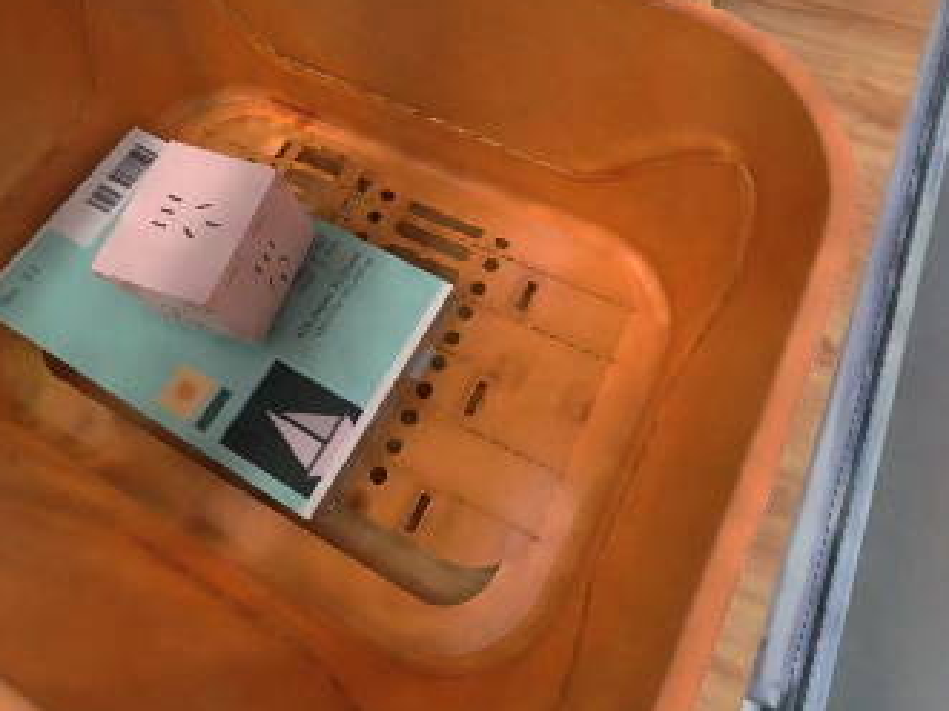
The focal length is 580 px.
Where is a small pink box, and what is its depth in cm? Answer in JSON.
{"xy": [199, 245], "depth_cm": 24.9}
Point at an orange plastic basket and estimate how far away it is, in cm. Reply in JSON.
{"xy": [563, 683], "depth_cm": 18.5}
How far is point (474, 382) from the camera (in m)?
0.302
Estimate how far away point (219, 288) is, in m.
0.243
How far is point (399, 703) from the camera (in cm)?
21.6
